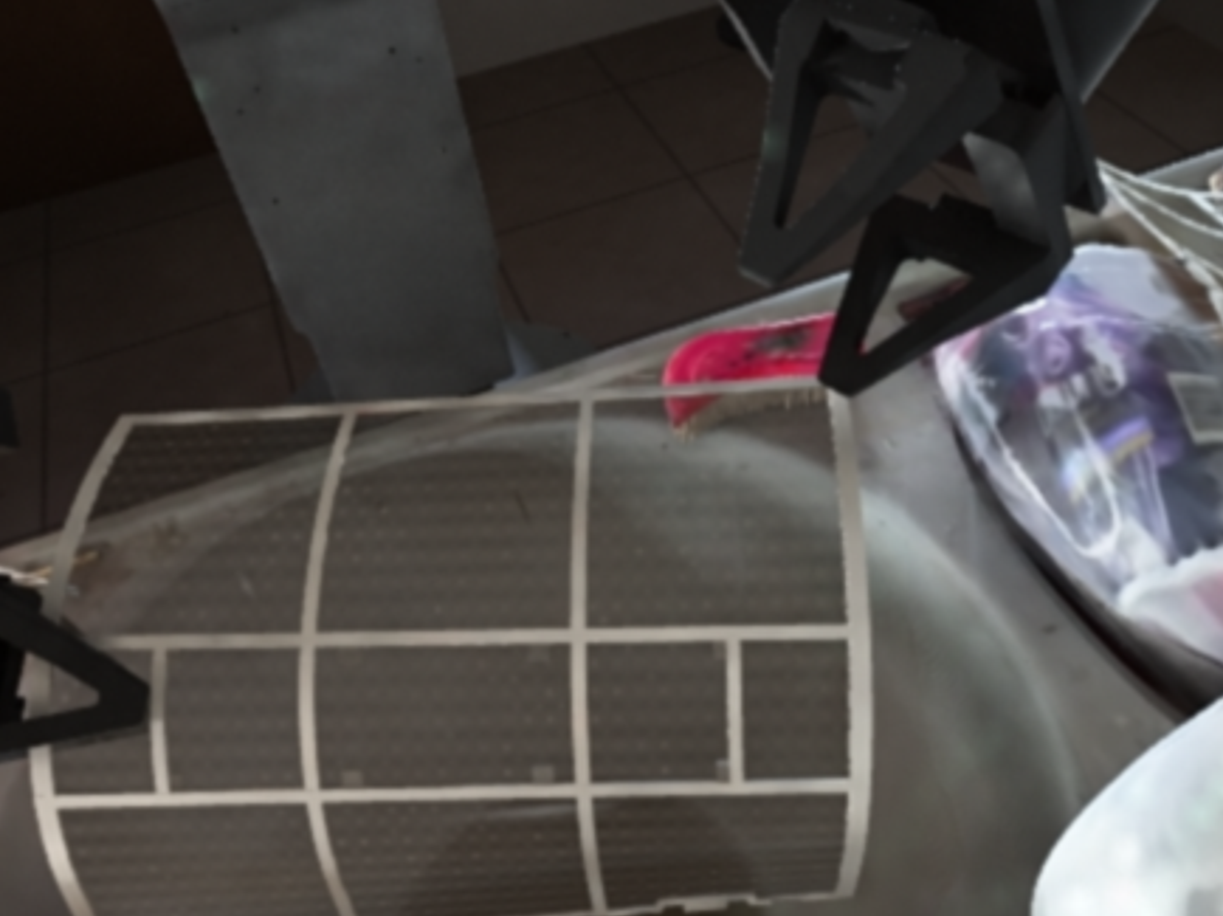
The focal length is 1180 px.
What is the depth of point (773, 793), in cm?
40.7
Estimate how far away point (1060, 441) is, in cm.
51.1
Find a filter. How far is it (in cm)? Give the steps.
Position in the image: (331, 666)
Edges: (149, 687), (870, 645)
Apparent size = √((870 - 149)² + (687 - 645)²) = 722 px
Actual size ≈ 25.0 cm
Distance from the camera = focal length · actual size / apparent size = 1180 · 25.0 / 722 = 40.9 cm
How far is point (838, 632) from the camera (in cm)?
39.6
